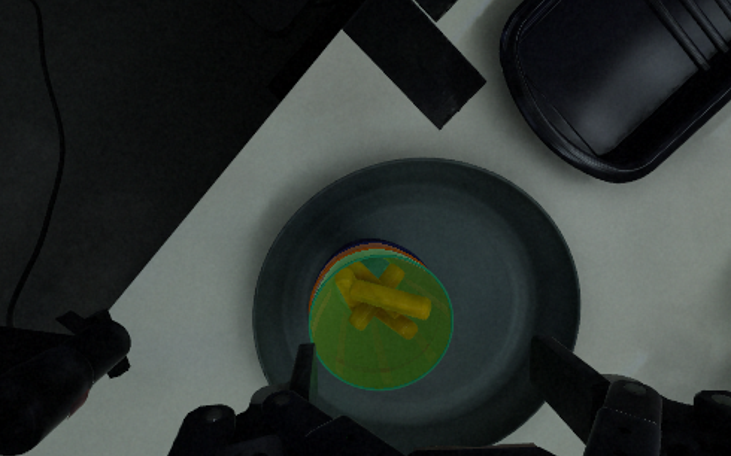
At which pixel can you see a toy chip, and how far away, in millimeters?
(355, 291), 237 millimeters

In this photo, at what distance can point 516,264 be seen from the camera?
329 millimetres

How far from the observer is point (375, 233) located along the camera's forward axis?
31.3cm

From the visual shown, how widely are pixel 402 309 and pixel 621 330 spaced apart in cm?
24.2

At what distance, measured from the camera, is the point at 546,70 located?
1.018 feet

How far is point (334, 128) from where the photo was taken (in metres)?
0.30

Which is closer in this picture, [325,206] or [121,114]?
[325,206]

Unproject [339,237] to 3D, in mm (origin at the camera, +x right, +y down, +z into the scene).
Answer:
(-23, 8, 311)

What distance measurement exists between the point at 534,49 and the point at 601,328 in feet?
0.79

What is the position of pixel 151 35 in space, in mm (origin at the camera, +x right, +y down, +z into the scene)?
(-566, -506, 972)

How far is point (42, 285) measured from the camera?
3.414 ft

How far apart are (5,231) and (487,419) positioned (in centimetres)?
133.6

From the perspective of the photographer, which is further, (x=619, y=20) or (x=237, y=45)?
(x=237, y=45)

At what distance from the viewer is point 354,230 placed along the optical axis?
12.25 inches

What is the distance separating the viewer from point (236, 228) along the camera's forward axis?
307 mm

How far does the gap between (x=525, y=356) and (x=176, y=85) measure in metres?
1.05

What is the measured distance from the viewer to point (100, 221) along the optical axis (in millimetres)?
1031
